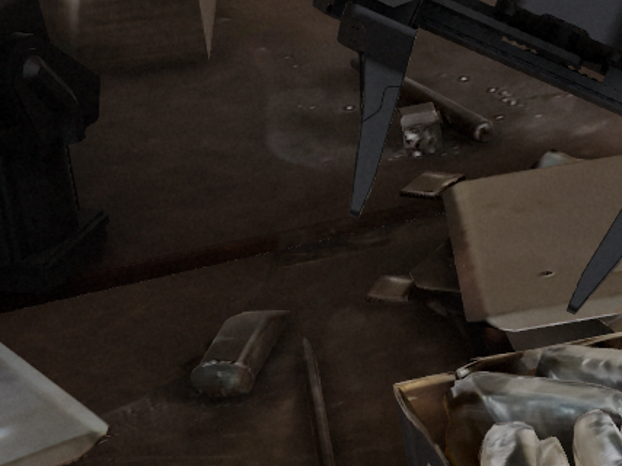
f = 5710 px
The photo places the surface at x=437, y=74 at a depth of 2.9 m.
Measured from the camera, the surface at x=325, y=421 is 2.5 m away.
The surface at x=335, y=383 appears at a camera distance of 2.6 m.
The direct distance between the surface at x=437, y=74 and the surface at x=335, y=383 works out to 0.4 m.
The distance between the lens and the surface at x=211, y=233 is 2.7 m.
A straight line from the surface at x=211, y=233 to the surface at x=316, y=291 would be 0.1 m long.
